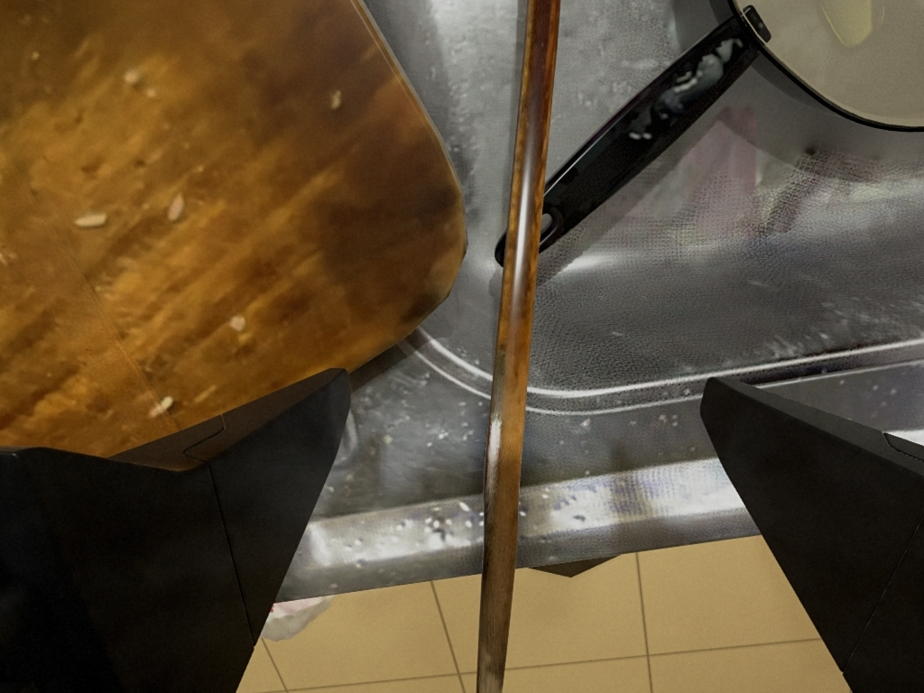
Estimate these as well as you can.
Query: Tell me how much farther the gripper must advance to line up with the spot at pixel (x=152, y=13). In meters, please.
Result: 0.046 m
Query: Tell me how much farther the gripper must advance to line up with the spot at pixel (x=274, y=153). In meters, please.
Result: 0.047 m
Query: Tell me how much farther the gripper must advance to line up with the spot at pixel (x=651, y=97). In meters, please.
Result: 0.135 m
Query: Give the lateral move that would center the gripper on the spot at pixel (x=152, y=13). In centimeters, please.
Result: Left by 10.0 cm
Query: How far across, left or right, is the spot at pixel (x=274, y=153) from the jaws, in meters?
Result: Left by 0.073 m
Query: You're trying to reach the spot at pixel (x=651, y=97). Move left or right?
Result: Right
